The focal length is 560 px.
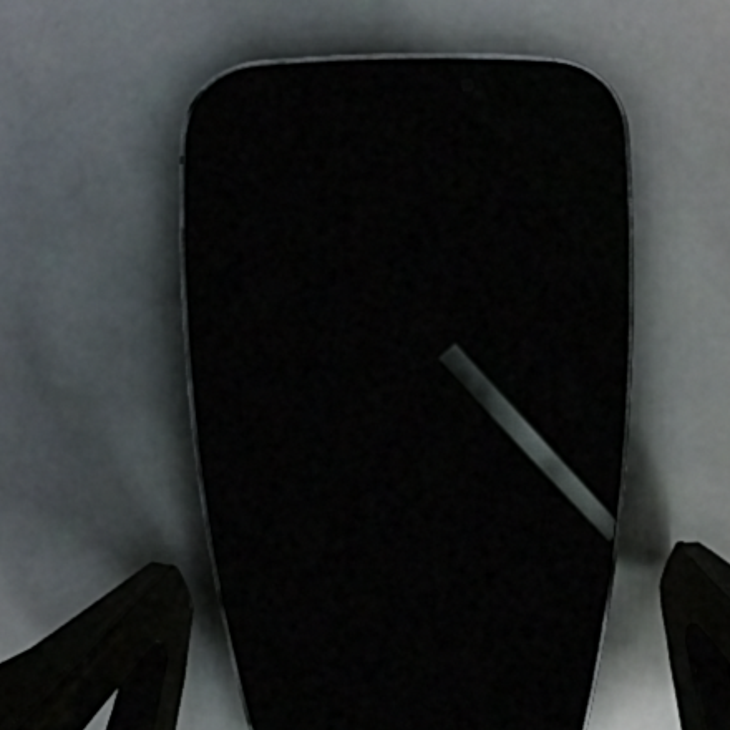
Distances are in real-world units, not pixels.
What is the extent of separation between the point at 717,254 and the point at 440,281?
54mm

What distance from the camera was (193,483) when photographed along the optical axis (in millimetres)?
102

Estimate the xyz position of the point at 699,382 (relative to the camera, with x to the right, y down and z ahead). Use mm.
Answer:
(62, 5, 92)

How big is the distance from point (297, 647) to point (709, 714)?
0.243 feet

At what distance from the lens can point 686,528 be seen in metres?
0.097

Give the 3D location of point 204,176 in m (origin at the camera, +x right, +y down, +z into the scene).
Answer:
(-0.025, -0.028, 0.081)

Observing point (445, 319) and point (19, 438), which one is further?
point (19, 438)

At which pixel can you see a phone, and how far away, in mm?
(374, 478), 89 mm

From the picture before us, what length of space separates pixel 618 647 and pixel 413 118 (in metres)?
0.112

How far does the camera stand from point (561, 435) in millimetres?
85

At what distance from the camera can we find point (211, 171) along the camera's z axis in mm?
81

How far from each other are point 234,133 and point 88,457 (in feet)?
0.224

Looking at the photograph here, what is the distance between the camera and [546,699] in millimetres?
96

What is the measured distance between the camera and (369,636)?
9.5 centimetres

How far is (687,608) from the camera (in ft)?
0.269

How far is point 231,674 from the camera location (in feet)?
0.359
